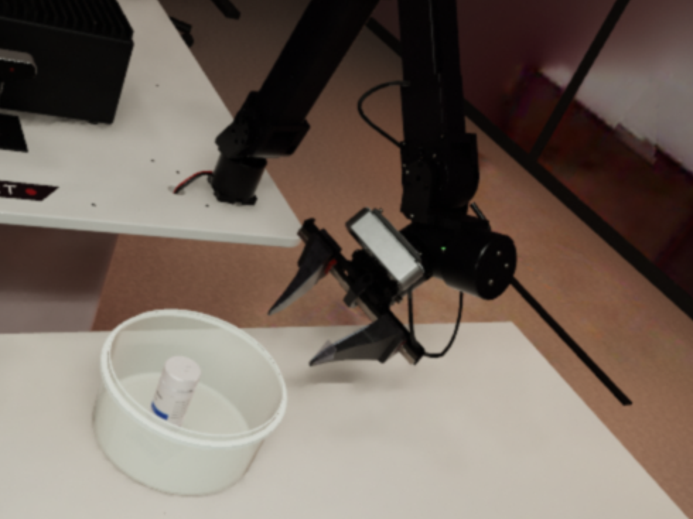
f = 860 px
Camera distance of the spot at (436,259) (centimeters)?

83.5

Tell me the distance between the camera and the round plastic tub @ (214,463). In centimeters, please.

65.7

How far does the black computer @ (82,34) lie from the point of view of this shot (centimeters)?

104.6

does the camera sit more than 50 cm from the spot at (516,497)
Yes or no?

yes

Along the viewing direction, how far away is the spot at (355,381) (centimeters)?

89.2

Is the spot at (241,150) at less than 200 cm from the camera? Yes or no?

yes

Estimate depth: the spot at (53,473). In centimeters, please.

64.3

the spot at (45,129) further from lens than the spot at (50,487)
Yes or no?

yes

